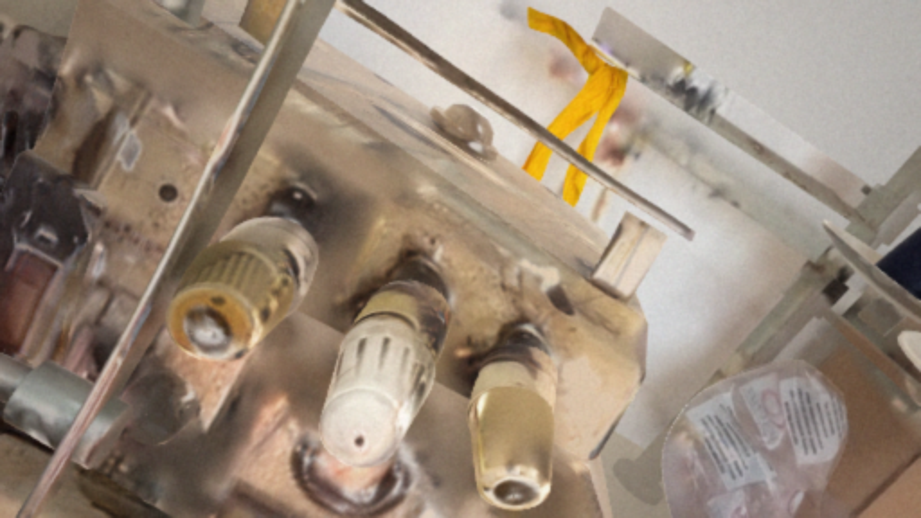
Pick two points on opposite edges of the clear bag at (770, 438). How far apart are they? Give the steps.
Actual span ≈ 12.8 cm
Edge pixels: (666, 438), (847, 438)
Span in pixels = 847 - 666 = 181 px
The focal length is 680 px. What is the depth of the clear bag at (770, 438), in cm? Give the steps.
Depth = focal length × actual span / span in pixels = 680 × 12.8 / 181 = 48.1 cm
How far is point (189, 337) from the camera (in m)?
0.11
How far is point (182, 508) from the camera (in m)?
0.17
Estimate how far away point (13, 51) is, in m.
0.16
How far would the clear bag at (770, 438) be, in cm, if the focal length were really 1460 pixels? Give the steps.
Depth = focal length × actual span / span in pixels = 1460 × 12.8 / 181 = 103.2 cm
